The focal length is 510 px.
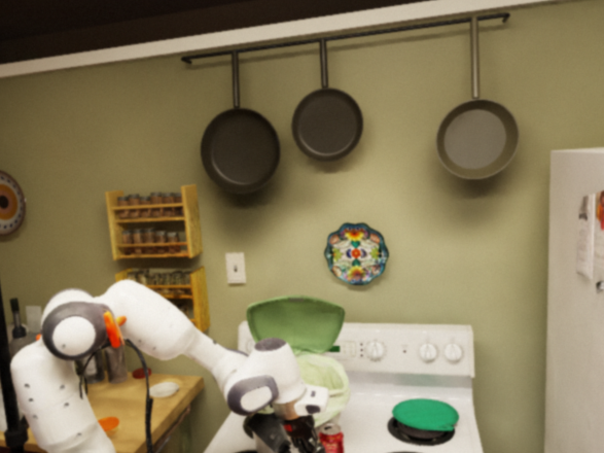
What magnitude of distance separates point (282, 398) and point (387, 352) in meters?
0.614

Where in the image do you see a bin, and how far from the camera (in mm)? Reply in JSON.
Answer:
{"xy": [287, 321], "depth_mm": 1469}

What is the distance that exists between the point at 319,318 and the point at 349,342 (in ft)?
0.822

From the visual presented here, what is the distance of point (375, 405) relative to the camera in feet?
5.430

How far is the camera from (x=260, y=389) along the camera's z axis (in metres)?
1.062

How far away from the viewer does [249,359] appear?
1.093m

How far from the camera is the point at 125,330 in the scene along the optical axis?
948 mm

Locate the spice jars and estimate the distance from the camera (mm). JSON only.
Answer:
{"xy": [149, 233], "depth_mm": 1840}

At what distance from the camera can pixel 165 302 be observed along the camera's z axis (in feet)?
3.272

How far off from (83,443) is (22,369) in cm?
21.0

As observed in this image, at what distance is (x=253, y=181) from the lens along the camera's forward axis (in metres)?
1.737

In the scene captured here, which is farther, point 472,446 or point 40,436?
point 472,446

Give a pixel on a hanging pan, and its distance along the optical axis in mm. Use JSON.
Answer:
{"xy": [242, 135], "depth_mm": 1722}

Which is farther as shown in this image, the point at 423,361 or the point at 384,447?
the point at 423,361

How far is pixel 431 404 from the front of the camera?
161.1 cm

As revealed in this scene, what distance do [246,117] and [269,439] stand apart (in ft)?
3.398

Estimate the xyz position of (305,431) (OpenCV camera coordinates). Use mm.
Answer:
(7, 463, 1139)

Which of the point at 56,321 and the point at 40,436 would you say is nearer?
the point at 56,321

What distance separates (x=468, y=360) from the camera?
157.7cm

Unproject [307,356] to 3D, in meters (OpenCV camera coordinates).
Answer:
(0.015, 0.383, 1.493)
